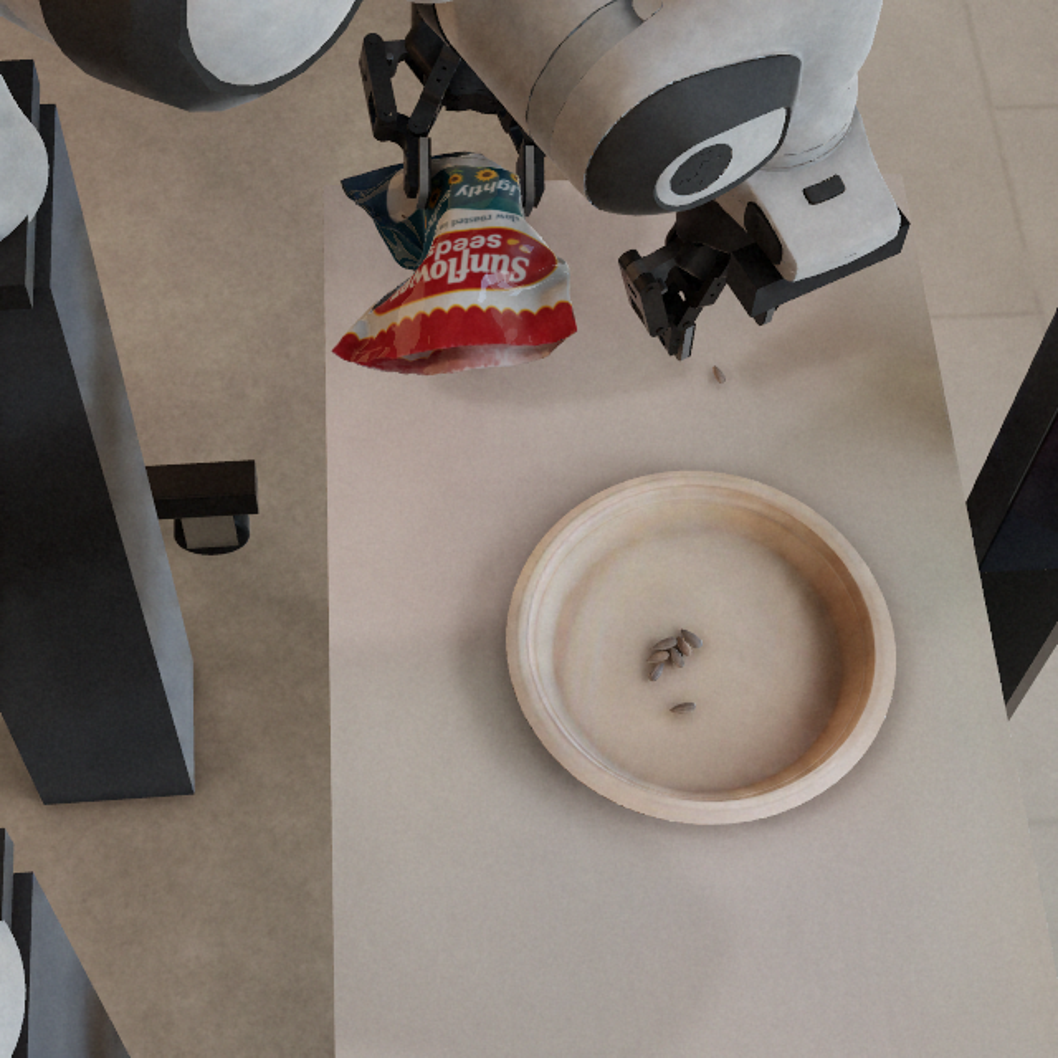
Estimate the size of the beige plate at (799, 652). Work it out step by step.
True size ~ 22.0 cm
Edge pixels: (565, 514), (834, 783)
Size in the image = sqrt((834 - 565)**2 + (783 - 514)**2) = 380 px
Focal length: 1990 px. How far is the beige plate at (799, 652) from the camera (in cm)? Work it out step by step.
Distance from the camera = focal length * true size / size in the image = 1990 * 22.0 / 380 = 115.2 cm
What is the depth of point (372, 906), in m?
1.07
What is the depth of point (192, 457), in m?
2.06
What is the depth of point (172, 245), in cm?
218.7
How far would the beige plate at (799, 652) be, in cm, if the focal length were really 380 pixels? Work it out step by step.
Distance from the camera = focal length * true size / size in the image = 380 * 22.0 / 380 = 22.0 cm
